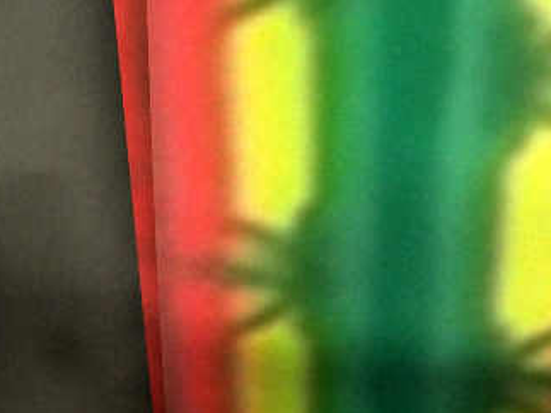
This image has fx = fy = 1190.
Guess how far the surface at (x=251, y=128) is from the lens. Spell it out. One hundred seven millimetres.
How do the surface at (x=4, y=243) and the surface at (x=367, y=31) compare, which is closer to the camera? The surface at (x=367, y=31).
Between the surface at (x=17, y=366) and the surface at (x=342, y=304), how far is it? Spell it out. Forty millimetres.
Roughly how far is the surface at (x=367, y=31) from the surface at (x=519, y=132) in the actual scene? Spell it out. Seventeen millimetres.
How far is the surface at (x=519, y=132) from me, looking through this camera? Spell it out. One hundred six millimetres.
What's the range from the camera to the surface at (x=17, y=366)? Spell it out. One hundred thirty-four millimetres.
